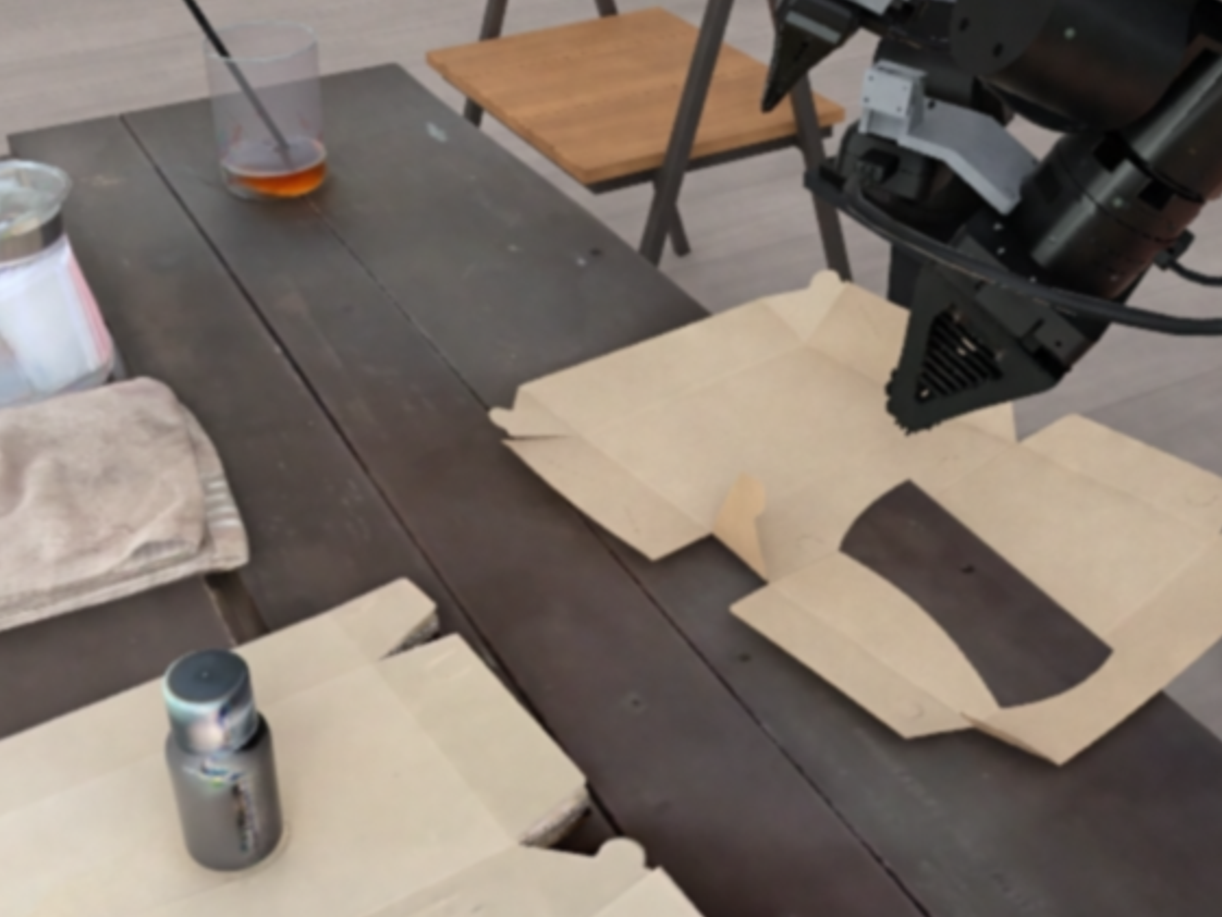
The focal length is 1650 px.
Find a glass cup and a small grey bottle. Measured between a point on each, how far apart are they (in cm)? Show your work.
Glass cup: pixel (255, 81), depth ≈ 117.1 cm
Small grey bottle: pixel (221, 800), depth ≈ 62.4 cm
Offset across the image ≈ 33.9 cm
Depth offset = 117.1 - 62.4 = 54.7 cm
Total distance = √(offset across the image² + depth offset²) = √(33.9² + 54.7²) = 64.4 cm
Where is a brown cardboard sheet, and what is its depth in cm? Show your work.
Pixel: (1092, 530)
Edge pixels: (584, 363), (1191, 663)
Span in pixels = √((1191 - 584)² + (663 - 363)²) = 677 px
True span ≈ 36.9 cm
Distance = focal length × true span / span in pixels = 1650 × 36.9 / 677 = 89.9 cm
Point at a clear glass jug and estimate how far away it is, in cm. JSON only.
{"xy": [53, 334], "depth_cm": 94.9}
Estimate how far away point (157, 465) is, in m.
0.894
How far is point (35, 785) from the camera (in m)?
0.687
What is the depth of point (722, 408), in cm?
95.6
